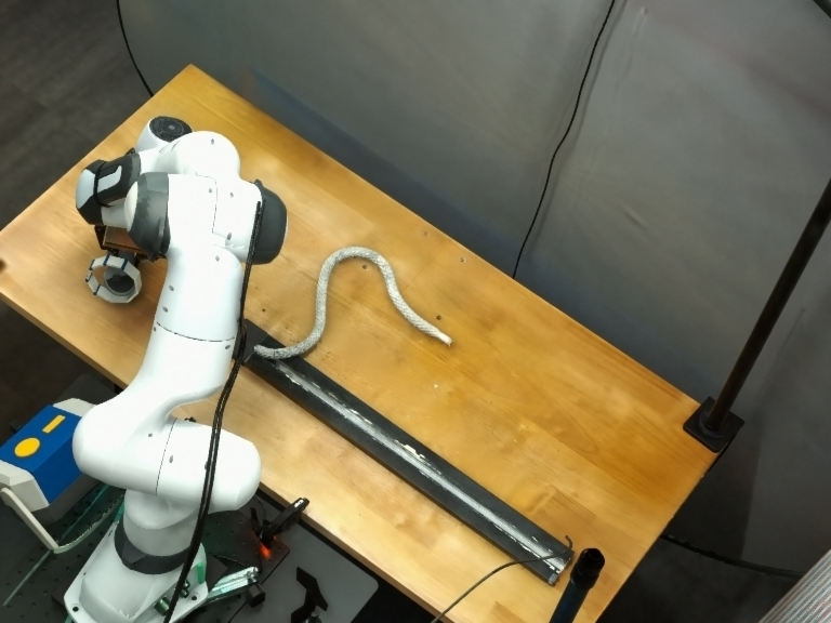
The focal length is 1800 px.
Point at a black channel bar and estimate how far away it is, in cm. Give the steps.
Pixel: (464, 491)
Opposite edges: (383, 466), (406, 432)
Span in pixels = √((406 - 383)² + (466 - 432)²) = 41 px
Actual span ≈ 7.1 cm
Distance = focal length · actual span / span in pixels = 1800 · 7.1 / 41 = 311.7 cm
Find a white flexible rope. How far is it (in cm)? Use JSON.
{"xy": [388, 281], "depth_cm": 309.9}
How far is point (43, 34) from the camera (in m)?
4.269
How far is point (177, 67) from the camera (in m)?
3.756
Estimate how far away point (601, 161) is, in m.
3.035
